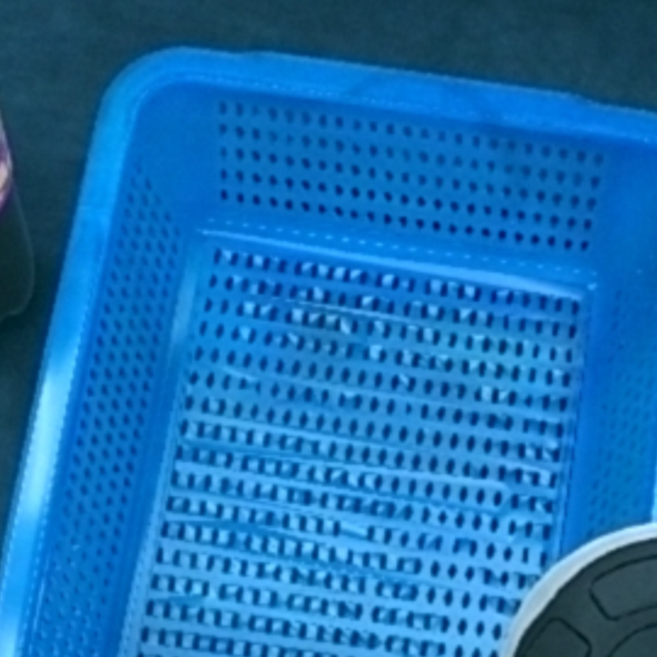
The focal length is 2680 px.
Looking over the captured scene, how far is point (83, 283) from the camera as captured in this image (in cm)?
112.3

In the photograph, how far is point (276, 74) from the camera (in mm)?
1165

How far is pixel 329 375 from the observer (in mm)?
1218

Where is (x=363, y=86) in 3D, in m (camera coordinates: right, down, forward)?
(0.015, -0.105, 1.163)

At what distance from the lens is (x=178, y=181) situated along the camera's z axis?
1.214 metres

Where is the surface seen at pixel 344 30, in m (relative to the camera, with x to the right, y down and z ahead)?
(0.008, -0.144, 1.287)

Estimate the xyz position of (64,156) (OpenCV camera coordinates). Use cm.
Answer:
(-12.5, -8.1, 126.2)

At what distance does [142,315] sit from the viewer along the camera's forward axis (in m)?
1.184

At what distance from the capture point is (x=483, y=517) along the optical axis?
1.190 m

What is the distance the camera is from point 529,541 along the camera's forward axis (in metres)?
1.185

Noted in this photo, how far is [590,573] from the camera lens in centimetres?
58.2

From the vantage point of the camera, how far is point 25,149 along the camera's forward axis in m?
1.264
